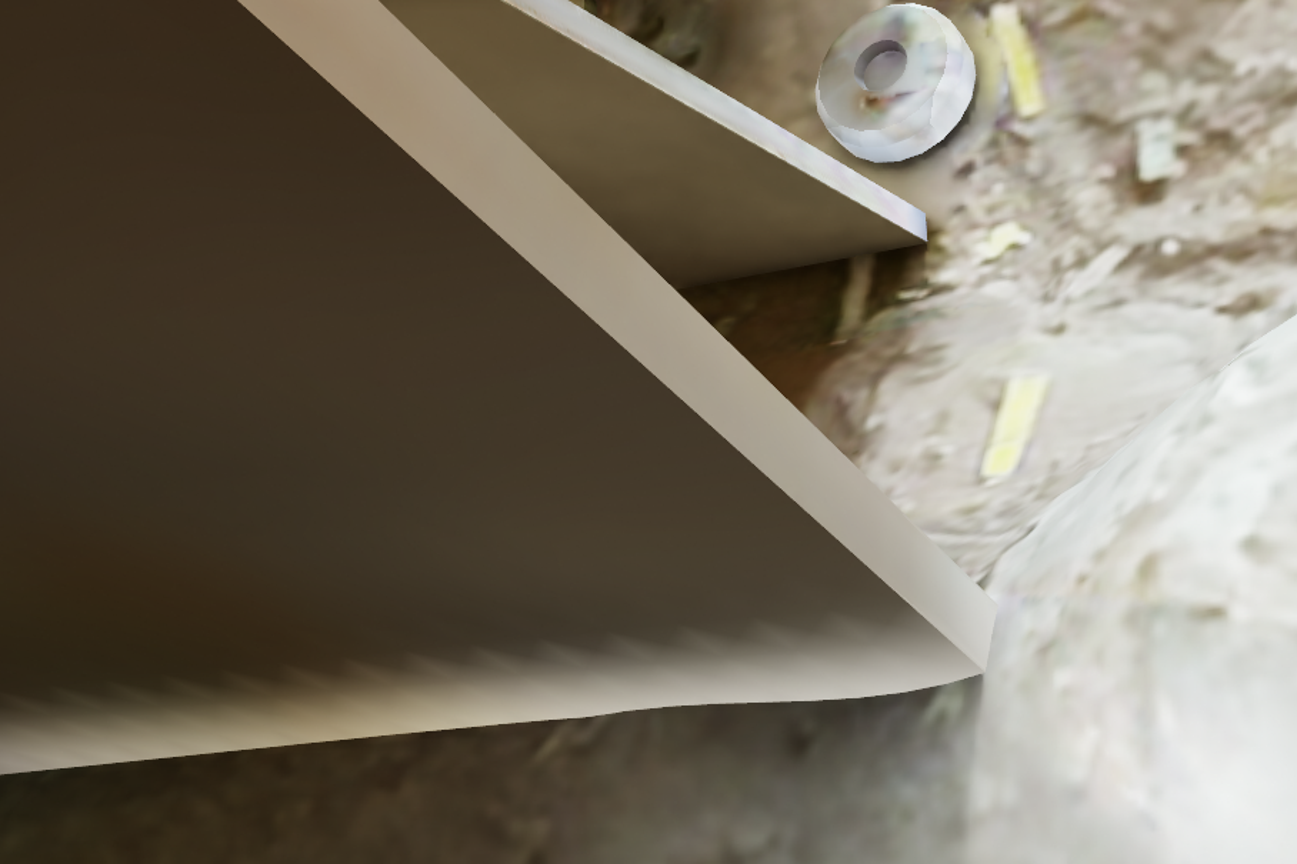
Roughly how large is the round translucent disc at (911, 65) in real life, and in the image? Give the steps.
Physical size ≈ 7.8 cm
Endpoints: (837, 140), (953, 24)
Size in the image = √((953 - 837)² + (140 - 24)²) = 164 px
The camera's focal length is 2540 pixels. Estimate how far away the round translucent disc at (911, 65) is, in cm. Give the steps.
Distance from the camera = focal length · physical size / size in the image = 2540 · 7.8 / 164 = 120.8 cm
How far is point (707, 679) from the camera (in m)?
0.969
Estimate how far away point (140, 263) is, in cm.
66.8
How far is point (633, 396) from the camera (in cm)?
72.3
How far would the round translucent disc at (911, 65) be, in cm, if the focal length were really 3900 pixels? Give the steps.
Distance from the camera = focal length · physical size / size in the image = 3900 · 7.8 / 164 = 185.5 cm
